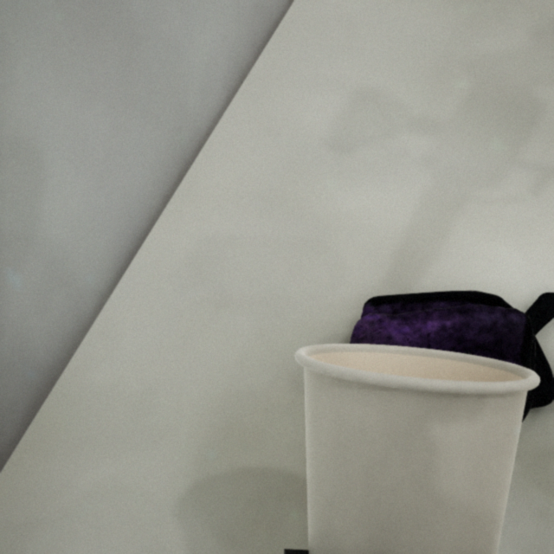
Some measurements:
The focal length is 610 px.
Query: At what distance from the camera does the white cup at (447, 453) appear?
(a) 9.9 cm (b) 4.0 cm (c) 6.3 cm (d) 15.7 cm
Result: (d) 15.7 cm
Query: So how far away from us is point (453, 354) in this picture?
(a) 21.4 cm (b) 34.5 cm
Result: (a) 21.4 cm
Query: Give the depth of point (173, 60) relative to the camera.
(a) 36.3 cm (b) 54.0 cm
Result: (b) 54.0 cm
